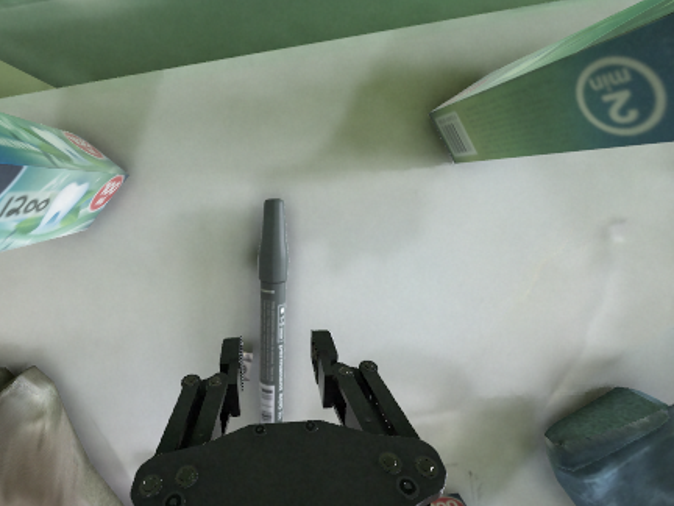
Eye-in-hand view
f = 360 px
Along the camera's viewing axis, the dark grey marker cap at [278, 250] is 19.0 cm out.
Of the spot at [239, 497] and the spot at [89, 224], the shallower in depth is the spot at [239, 497].
The distance from the camera to the spot at [590, 497] is 24.9 cm.
The dark grey marker cap at [278, 250] and the spot at [239, 497] sit about 11.6 cm from each other.
The spot at [35, 425] appears at a camera distance of 17.2 cm.
